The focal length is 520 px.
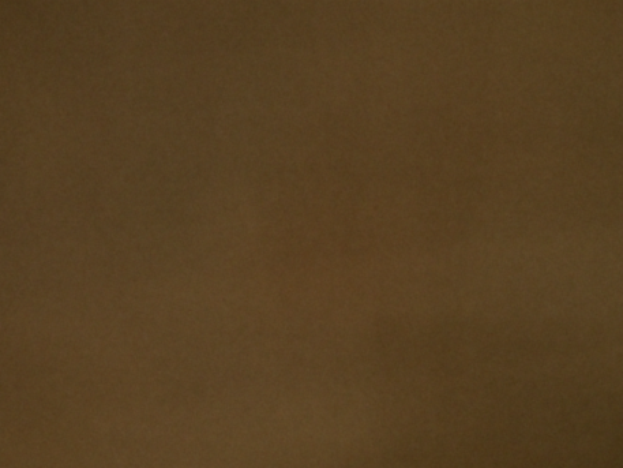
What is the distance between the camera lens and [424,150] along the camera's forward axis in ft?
0.10

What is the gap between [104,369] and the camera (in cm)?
3.1

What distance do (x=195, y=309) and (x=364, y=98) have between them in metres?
0.01

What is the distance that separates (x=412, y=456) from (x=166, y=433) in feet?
0.05

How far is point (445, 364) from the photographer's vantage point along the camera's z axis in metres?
0.03

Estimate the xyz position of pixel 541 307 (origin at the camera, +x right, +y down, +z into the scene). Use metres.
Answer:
(0.015, 0.005, 0.033)

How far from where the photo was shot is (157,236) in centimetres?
2.9

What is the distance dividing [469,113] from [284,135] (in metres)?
0.01

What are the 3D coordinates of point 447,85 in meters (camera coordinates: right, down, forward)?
(0.007, -0.008, 0.028)

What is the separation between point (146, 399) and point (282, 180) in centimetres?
1.5

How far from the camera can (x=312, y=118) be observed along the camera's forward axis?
0.03 meters

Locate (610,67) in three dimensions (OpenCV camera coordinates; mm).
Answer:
(17, -9, 29)

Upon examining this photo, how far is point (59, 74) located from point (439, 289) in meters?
0.02

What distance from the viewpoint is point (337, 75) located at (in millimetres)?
27

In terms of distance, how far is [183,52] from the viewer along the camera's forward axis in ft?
0.09

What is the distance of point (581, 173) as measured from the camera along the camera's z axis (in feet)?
0.10

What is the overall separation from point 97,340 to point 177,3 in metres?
0.02

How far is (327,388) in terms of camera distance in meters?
0.03
